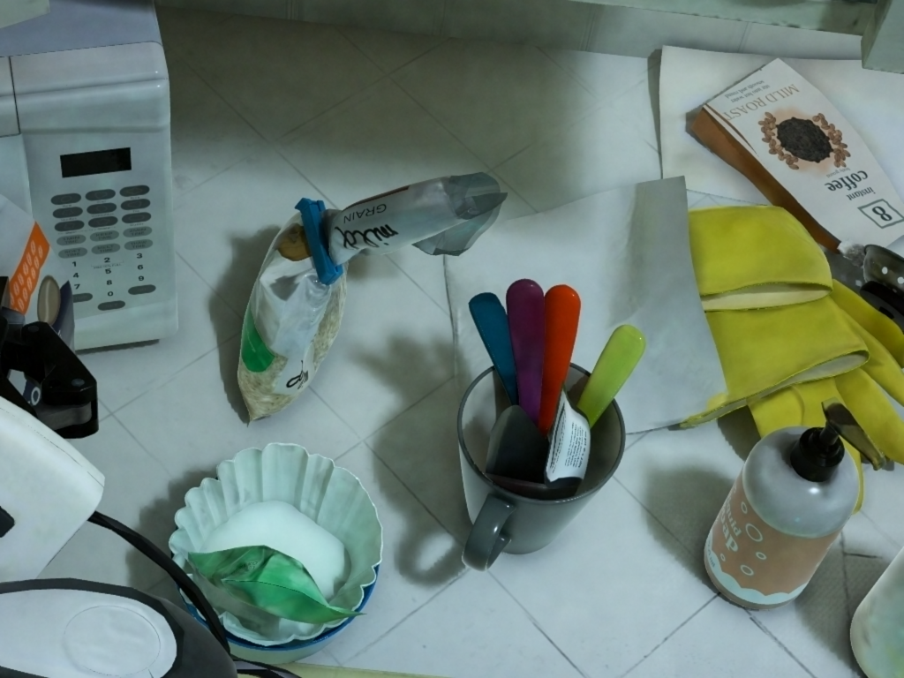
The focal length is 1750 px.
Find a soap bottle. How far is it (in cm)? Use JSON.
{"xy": [768, 499], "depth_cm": 97.5}
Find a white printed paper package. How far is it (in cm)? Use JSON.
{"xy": [794, 141], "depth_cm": 124.8}
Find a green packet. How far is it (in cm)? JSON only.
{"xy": [268, 586], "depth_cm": 93.6}
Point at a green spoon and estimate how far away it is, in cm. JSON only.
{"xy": [609, 371], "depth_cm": 101.2}
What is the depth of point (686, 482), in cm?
111.3
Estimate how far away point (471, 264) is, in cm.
118.5
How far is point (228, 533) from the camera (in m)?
1.038
